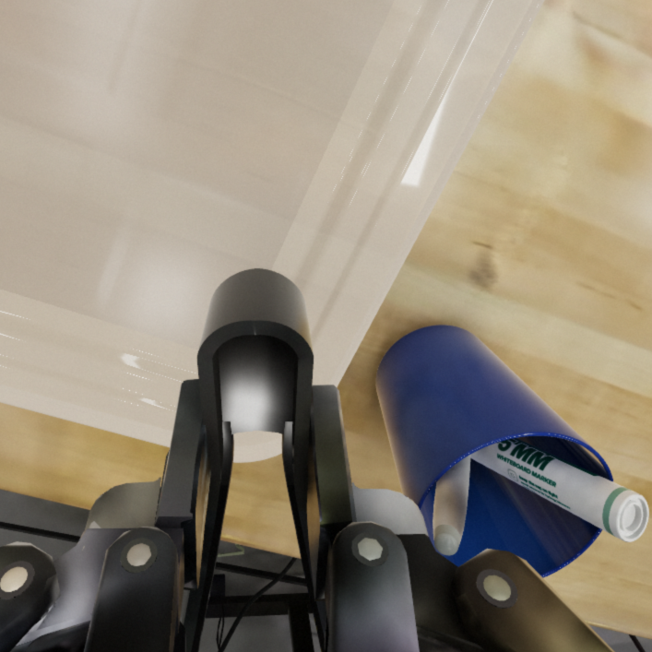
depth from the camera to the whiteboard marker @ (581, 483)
I'd estimate 24.7 cm.
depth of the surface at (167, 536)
It's about 10.0 cm away.
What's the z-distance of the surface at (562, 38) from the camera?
Somewhere near 25.1 cm.
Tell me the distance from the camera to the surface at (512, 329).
32.8 cm.
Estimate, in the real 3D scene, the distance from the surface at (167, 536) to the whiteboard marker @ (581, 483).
Approximately 19.2 cm.
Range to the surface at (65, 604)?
Close to 9.4 cm.
